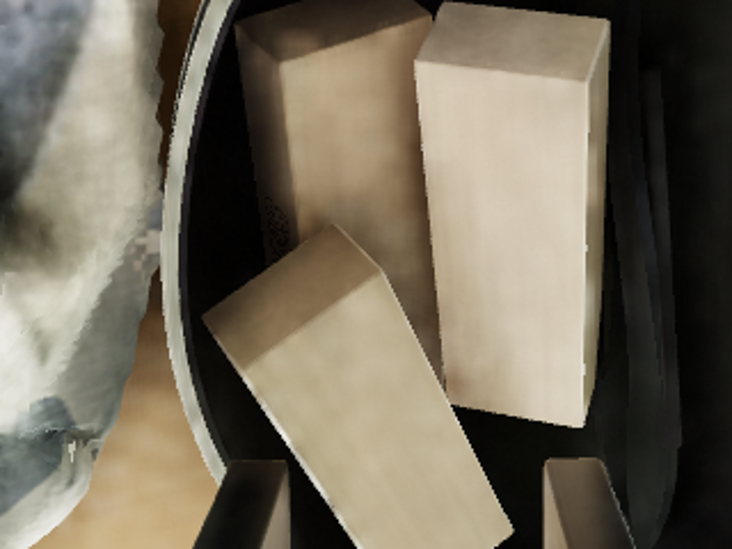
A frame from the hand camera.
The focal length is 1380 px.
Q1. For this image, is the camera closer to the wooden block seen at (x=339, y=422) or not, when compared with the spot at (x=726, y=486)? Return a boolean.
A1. True

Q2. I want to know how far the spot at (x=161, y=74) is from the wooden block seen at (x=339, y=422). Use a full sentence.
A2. The distance from the spot at (x=161, y=74) to the wooden block seen at (x=339, y=422) is 0.058 m.

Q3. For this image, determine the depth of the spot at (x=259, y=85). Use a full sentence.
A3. The spot at (x=259, y=85) lies at roughly 0.199 m from the camera.

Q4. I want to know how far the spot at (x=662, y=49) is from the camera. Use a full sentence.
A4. The depth of the spot at (x=662, y=49) is 0.207 m.

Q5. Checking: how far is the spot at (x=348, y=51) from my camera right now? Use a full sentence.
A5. The distance between the lens and the spot at (x=348, y=51) is 0.194 m.

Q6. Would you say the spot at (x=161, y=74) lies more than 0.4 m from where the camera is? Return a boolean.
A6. False

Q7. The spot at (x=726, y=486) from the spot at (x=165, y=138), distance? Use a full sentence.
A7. In the real scene, the spot at (x=726, y=486) and the spot at (x=165, y=138) are separated by 0.126 m, point to point.

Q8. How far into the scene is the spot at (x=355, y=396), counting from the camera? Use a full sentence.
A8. Relative to the camera, the spot at (x=355, y=396) sits at a depth of 0.209 m.

